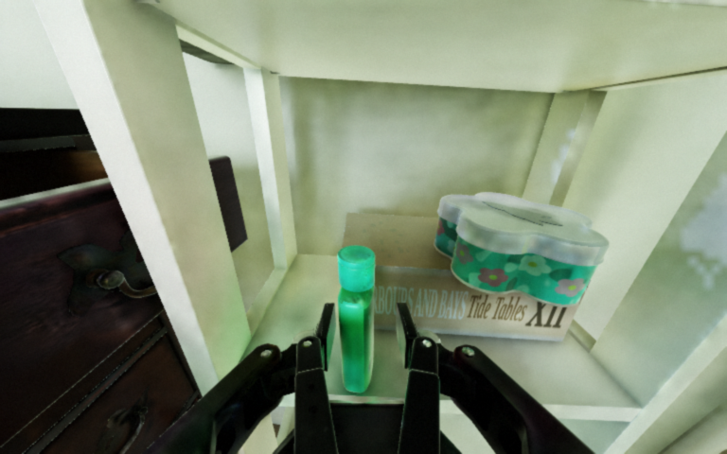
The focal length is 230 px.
direct distance the flower shaped trinket box seen at x=478, y=270–the green bottle seen at x=361, y=274: 84 mm
farther from camera (the flower shaped trinket box seen at x=478, y=270 vs the green bottle seen at x=361, y=274): The flower shaped trinket box
the flower-shaped box lid seen at x=530, y=233 z distance from camera: 143 mm
the point at x=302, y=184 z-depth: 335 mm
measured depth of the point at x=359, y=1: 82 mm
